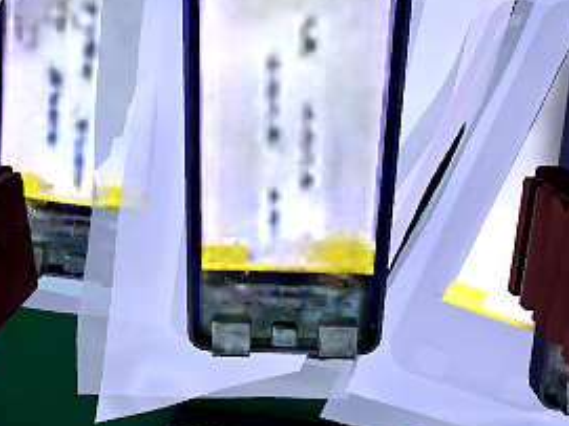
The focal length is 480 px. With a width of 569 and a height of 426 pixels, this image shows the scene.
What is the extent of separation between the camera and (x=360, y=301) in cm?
17.0

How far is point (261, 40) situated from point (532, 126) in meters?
0.090

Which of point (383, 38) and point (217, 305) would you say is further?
point (217, 305)

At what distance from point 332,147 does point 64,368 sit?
9.38 inches

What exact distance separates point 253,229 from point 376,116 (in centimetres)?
5.1

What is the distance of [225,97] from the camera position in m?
0.136

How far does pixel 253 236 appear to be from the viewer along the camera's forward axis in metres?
0.151

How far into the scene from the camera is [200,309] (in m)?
0.170

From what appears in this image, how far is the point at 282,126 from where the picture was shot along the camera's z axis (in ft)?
0.456

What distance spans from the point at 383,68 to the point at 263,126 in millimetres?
38

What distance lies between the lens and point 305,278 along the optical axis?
16.7cm

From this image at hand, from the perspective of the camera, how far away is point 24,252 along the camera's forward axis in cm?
7.8

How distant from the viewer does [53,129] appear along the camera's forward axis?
165mm

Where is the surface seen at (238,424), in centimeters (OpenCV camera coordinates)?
(-2.7, 12.0, 29.5)

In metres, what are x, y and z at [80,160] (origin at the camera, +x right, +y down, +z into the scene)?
(-0.073, -0.019, 0.169)

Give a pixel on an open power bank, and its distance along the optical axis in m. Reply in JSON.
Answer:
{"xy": [318, 118], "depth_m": 0.138}
